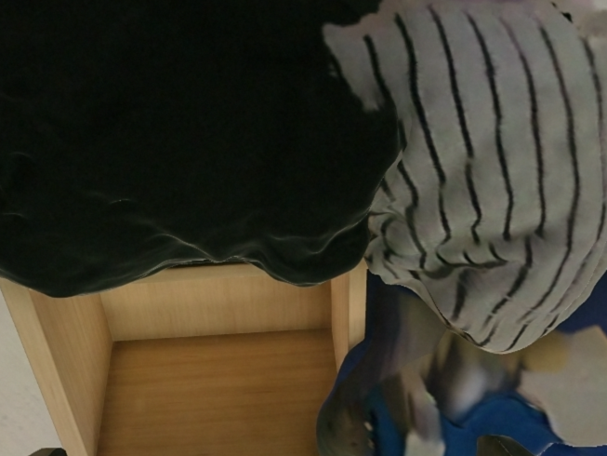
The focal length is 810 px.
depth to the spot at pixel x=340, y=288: 21 cm.
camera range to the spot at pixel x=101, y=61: 13 cm.
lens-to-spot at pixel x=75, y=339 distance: 22 cm.
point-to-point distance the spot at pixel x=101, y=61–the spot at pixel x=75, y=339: 11 cm.
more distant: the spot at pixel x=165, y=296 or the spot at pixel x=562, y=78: The spot at pixel x=165, y=296.
